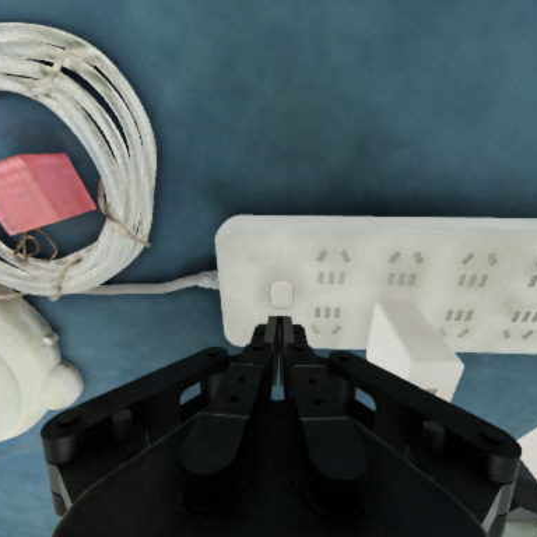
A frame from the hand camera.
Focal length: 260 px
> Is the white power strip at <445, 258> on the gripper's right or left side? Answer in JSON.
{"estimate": "right"}
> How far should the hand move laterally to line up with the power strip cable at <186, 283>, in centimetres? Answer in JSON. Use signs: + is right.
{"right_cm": -6.6}
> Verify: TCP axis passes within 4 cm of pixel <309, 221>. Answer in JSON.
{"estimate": false}
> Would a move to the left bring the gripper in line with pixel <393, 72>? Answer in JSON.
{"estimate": false}
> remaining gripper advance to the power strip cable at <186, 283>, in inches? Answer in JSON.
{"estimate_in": 1.3}
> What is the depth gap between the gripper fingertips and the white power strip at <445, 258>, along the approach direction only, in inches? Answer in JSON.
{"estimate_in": 0.5}
